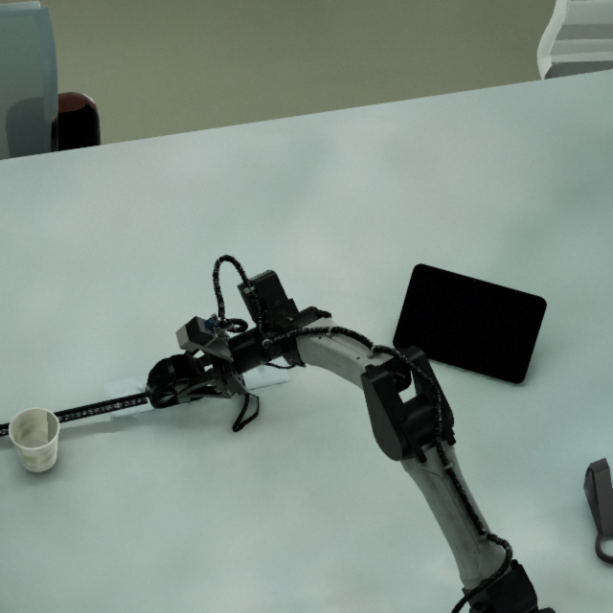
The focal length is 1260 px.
[request] Report the point-to-point distance between the white paper cup at column 41, row 433 and the black tablet at column 494, row 330. Give it in meters.
[reply] 0.74 m
[request] Report the point-to-point distance between pixel column 238, row 295 and the black tape measure at column 163, row 385. Give it in meters.
[reply] 0.31 m
[request] Report the point-to-point distance between pixel column 572, row 396 and pixel column 340, row 552. Give it in meters.
[reply] 0.49 m
[request] Report the point-to-point distance between pixel column 47, row 536 and pixel column 566, row 303. Give it in meters.
[reply] 0.97 m
[request] Report the point-to-point distance between pixel column 122, row 250 and pixel column 385, row 317. Give it in meters.
[reply] 0.48 m
[request] Depth reading at the black tape measure at column 163, row 385? Give it in meters.
[reply] 1.89 m
[request] How far does the white paper cup at column 41, row 433 lie from the point of view of this shot? Give it in meters.
[reply] 1.92 m
[request] Which is farther away in this picture, pixel column 238, row 295 or pixel column 340, row 552?
[reply] pixel column 238, row 295
